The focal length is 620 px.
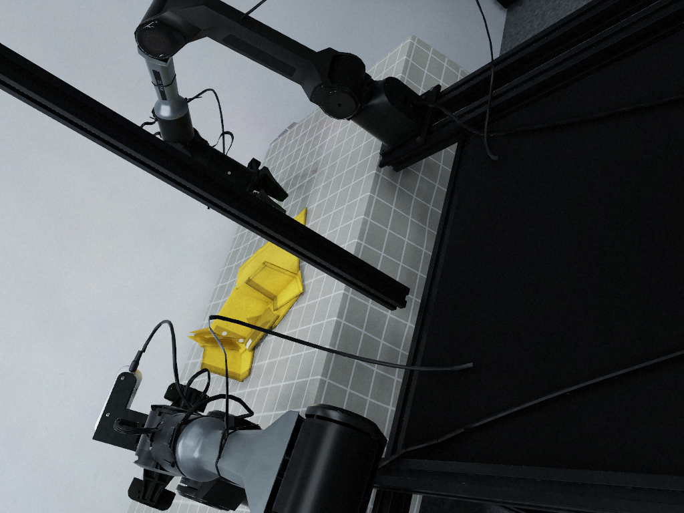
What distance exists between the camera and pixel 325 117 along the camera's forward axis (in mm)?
1419

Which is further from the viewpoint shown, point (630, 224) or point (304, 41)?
point (304, 41)

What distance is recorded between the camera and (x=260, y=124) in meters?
1.668

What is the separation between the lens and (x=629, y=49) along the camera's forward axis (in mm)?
725

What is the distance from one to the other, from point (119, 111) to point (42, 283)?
44.2cm

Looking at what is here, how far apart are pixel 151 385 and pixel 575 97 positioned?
3.293ft

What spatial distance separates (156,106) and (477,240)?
59.9cm

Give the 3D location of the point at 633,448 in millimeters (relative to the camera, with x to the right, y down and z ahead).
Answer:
(235, 155, 501)

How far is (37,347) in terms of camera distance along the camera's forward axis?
47.59 inches

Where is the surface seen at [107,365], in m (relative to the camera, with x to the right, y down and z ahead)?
(-0.482, 0.223, 1.278)

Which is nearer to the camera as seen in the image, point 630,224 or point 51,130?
point 630,224

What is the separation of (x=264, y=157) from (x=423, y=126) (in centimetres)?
74.7

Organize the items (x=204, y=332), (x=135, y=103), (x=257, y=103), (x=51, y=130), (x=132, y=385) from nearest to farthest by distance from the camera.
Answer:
(x=132, y=385) → (x=204, y=332) → (x=51, y=130) → (x=135, y=103) → (x=257, y=103)

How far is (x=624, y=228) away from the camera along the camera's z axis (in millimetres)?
613

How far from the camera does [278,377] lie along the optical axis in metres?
1.003

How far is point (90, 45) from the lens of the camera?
4.701 feet

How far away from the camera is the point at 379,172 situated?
1086 mm
